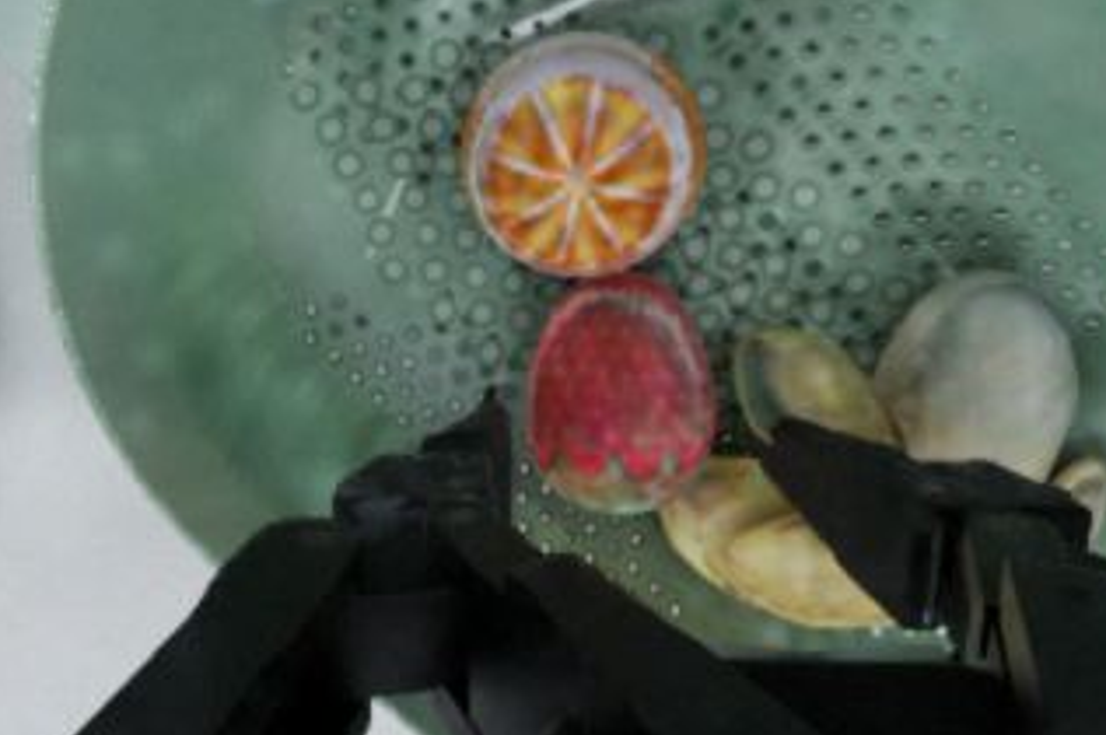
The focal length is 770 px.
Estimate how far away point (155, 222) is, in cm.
15.6
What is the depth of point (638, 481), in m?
0.181
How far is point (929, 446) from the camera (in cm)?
17.7
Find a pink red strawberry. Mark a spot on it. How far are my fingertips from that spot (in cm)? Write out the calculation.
Where the fingertips would meet: at (629, 421), depth ~ 19.2 cm
Pink red strawberry: at (638, 449), depth ~ 17.9 cm
Forward = object depth - fingertip depth = 17.9 - 19.2 = -1.3 cm
Right of the fingertips ~ 0.0 cm
Down from the fingertips ~ 0.5 cm
Straight-line distance = sqrt(forward**2 + right**2 + down**2) = sqrt((-1.3)**2 + 0.0**2 + 0.5**2) = 1.4 cm
